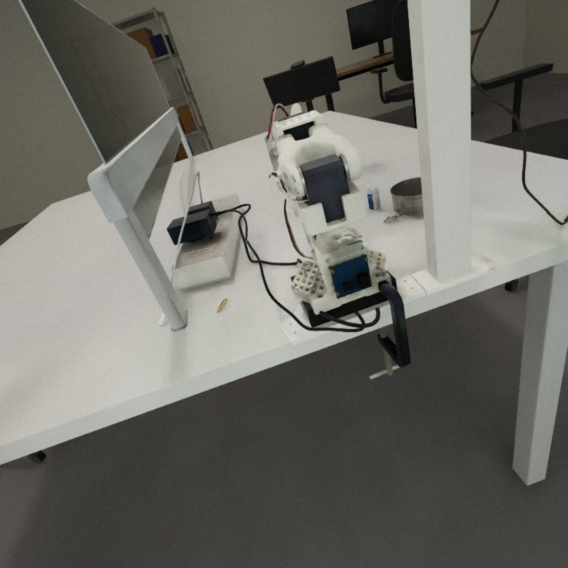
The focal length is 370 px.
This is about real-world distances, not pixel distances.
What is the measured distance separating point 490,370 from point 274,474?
2.463 ft

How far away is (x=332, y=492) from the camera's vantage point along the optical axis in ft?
3.266

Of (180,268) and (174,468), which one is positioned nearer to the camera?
(180,268)

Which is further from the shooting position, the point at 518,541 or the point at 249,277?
the point at 518,541

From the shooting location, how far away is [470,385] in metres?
1.152

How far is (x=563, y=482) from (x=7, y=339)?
3.945 feet

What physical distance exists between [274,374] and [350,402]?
333mm

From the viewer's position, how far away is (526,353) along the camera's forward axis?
0.705 m

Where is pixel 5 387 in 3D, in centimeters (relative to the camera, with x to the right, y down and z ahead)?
(-35.7, 13.3, 47.0)

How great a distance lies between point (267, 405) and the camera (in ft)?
4.288

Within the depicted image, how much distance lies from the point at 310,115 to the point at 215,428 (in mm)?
1175

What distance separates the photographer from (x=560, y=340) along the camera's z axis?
0.649 metres

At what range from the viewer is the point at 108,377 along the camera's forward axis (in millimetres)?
429

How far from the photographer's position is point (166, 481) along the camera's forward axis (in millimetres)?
1161

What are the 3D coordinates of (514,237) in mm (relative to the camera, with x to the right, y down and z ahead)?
(276, -55, 440)

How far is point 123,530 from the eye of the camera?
106.6 centimetres
